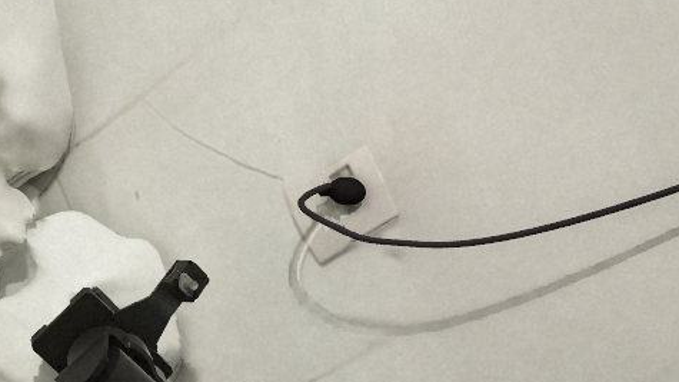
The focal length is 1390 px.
Pick the nearer of pixel x=120, y=335 and pixel x=25, y=276. Pixel x=120, y=335.
Compute the depth of pixel x=352, y=208 in camera coordinates. Round it. 1.17 meters.
How far is the wall socket at pixel x=385, y=206 located from pixel x=346, y=36? Round it. 0.15 meters.
How far does the camera sit from the wall socket at pixel x=385, y=206? Round it. 1.15 meters.
